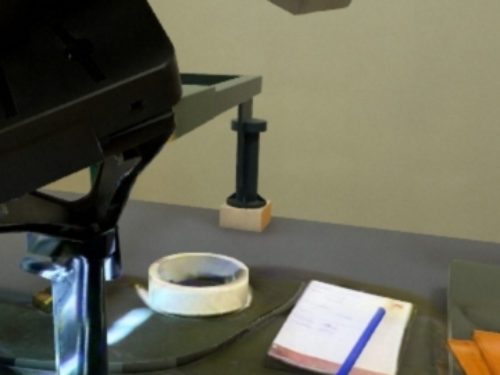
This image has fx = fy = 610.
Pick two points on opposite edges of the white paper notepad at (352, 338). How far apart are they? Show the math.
Physical size ≈ 8.8 cm
Opposite edges: (284, 322), (403, 351)
Size in the image = √((403 - 284)² + (351 - 322)²) = 122 px
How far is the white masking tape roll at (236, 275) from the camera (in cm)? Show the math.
Physical size ≈ 8.5 cm
Opposite edges: (148, 286), (248, 286)
Size in the image = 248 - 148 = 100 px
Distance = focal length · physical size / size in the image = 610 · 8.5 / 100 = 51.9 cm
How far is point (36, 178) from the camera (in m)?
0.118
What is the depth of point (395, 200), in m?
1.208
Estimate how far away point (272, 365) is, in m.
0.421
